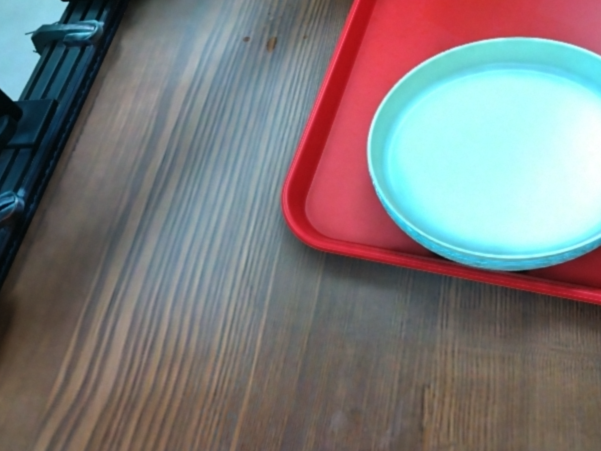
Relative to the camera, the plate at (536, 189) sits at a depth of 34 centimeters.
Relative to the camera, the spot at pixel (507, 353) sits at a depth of 32 centimeters.
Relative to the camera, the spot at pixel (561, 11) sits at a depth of 42 centimeters.
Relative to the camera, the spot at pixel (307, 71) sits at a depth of 47 centimeters.
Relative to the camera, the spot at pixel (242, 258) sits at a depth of 40 centimeters.
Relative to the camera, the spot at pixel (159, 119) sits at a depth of 49 centimeters.
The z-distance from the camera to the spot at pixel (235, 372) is 36 centimeters.
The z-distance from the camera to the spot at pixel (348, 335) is 35 centimeters.
